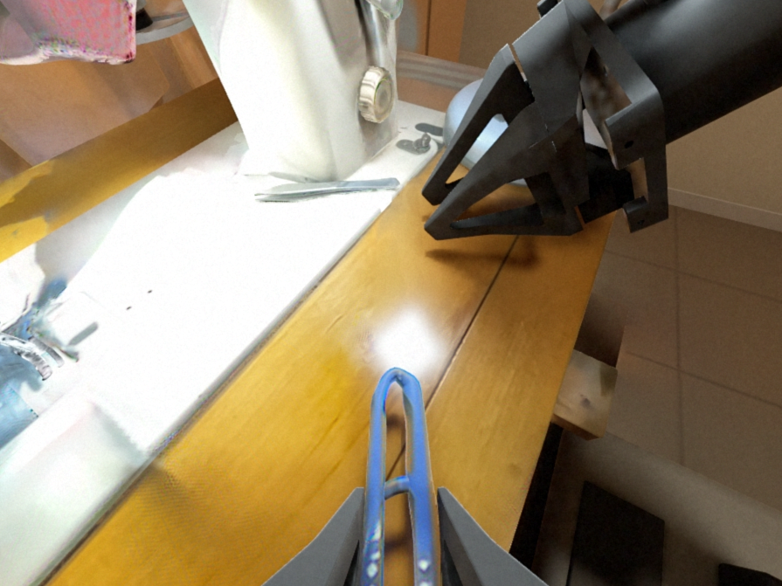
How long is a straight line from the fingertips to the round machine dial?
A: 30 mm
B: 229 mm
C: 60 mm
D: 117 mm
=> B
What left-right and up-down translation of the end effector aligns it with the metal tweezers, leaving depth alone?
A: left 66 mm / up 135 mm
B: right 66 mm / down 135 mm
C: right 66 mm / up 135 mm
D: left 66 mm / down 135 mm
=> A
Forward gap along the approach axis between gripper tips and the metal tweezers?
A: 244 mm
B: 131 mm
=> B
